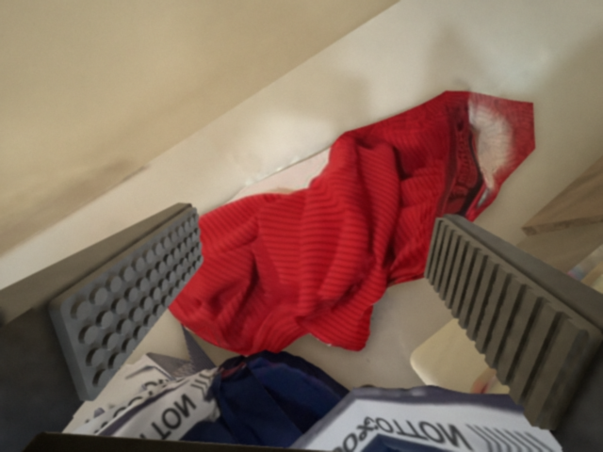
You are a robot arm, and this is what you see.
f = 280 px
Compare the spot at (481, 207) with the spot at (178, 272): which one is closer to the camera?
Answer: The spot at (178, 272).
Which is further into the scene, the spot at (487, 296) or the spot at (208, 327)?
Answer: The spot at (208, 327).
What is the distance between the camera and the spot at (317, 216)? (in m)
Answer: 0.213 m.
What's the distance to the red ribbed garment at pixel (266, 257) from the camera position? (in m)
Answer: 0.211 m.
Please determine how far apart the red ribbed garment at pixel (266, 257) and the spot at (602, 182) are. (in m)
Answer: 0.255 m.
